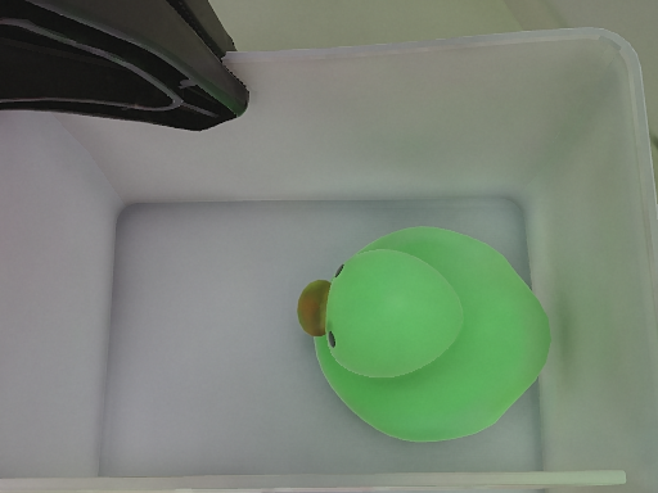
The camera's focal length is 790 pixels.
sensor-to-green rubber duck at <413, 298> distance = 14.7cm
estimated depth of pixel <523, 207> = 20.2cm
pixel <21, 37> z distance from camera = 13.3cm
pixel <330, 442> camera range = 19.0cm
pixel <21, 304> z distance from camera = 14.9cm
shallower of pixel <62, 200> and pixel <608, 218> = pixel <608, 218>
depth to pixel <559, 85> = 14.7cm
